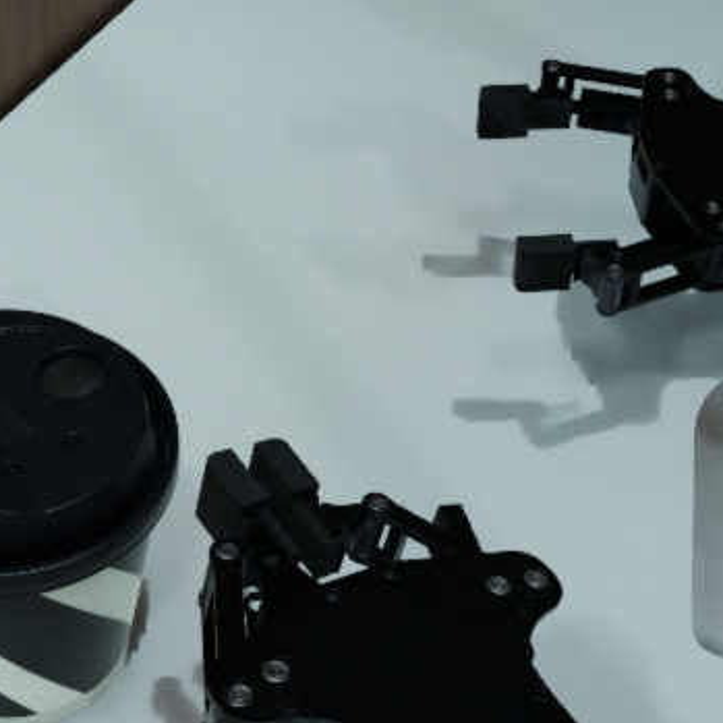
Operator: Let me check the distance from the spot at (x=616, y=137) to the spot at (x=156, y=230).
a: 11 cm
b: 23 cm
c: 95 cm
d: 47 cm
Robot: b
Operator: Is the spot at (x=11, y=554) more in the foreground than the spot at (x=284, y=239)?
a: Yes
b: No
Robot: a
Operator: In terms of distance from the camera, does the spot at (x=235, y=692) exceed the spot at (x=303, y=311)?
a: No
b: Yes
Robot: a
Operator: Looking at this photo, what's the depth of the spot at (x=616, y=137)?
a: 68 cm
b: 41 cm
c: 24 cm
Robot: a
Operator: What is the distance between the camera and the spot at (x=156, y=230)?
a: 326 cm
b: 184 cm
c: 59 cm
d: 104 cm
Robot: c
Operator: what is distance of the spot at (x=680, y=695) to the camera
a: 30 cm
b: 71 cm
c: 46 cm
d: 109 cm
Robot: c
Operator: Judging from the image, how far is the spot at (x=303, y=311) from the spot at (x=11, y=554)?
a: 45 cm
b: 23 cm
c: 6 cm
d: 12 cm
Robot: b
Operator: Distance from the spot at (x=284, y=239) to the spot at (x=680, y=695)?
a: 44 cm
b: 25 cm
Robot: b
